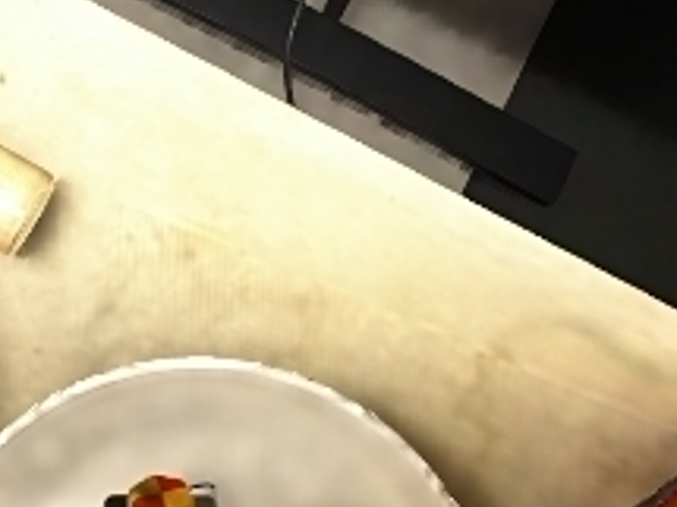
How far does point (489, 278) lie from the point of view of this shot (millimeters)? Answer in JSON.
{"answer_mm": 293}
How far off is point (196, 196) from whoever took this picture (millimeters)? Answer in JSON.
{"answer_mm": 275}
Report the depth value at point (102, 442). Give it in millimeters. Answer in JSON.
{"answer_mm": 251}
